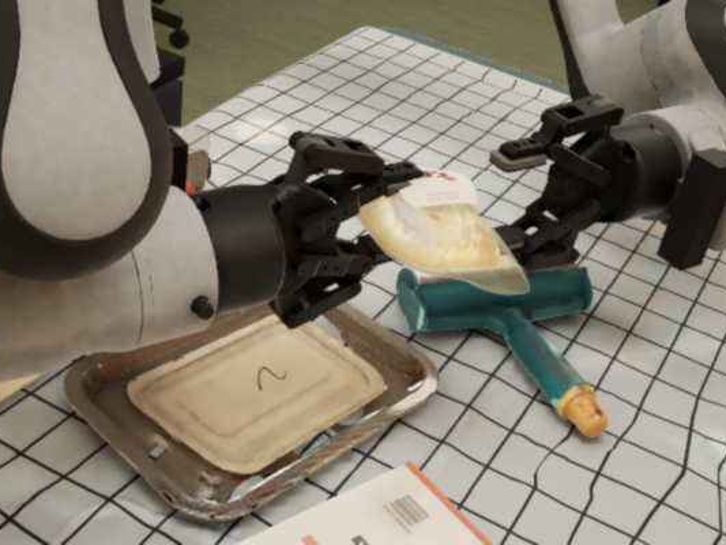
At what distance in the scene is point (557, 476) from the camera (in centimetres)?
75.2

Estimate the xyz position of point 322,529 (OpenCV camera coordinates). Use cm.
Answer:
(-2.5, 15.4, 61.8)

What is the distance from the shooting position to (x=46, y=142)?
1.375 feet

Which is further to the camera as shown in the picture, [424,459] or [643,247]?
[643,247]

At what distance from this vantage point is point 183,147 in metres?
0.632

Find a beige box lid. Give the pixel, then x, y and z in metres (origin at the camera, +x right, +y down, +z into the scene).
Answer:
(225, 379), at (-0.103, 0.080, 0.770)

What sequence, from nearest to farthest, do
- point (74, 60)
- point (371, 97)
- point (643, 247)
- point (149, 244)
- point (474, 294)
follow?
point (74, 60) → point (149, 244) → point (474, 294) → point (643, 247) → point (371, 97)

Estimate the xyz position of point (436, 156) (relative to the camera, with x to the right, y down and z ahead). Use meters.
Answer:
(0.082, -0.130, 1.151)

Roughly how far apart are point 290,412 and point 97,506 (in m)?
0.156

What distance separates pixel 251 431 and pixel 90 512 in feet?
0.412

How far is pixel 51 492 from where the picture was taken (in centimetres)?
66.6

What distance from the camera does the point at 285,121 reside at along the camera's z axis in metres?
1.168

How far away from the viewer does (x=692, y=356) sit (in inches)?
35.53

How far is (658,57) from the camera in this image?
85.3 centimetres

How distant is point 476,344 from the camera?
34.18 inches

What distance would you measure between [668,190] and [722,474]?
0.726 ft

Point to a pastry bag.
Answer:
(470,254)

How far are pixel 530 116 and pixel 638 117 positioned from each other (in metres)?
0.468

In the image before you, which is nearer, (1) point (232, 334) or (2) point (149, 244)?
(2) point (149, 244)
